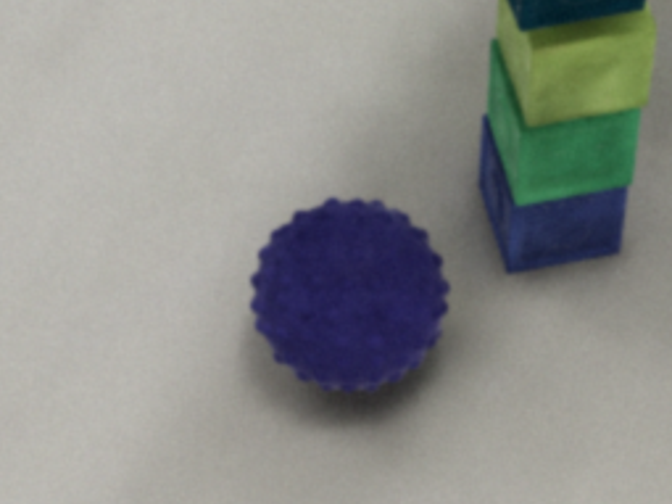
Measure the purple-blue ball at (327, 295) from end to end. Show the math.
Physical span ≈ 8.2 cm
Edges: (255, 295), (448, 295)
Span in the image = 448 - 255 = 193 px
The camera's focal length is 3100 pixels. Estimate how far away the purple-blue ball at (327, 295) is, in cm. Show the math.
Depth = focal length · physical span / span in the image = 3100 · 8.2 / 193 = 131.7 cm
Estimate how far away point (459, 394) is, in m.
1.370
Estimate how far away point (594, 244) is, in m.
1.409
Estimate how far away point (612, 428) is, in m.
1.364
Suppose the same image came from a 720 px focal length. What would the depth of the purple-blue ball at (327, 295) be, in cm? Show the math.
Depth = focal length · physical span / span in the image = 720 · 8.2 / 193 = 30.6 cm
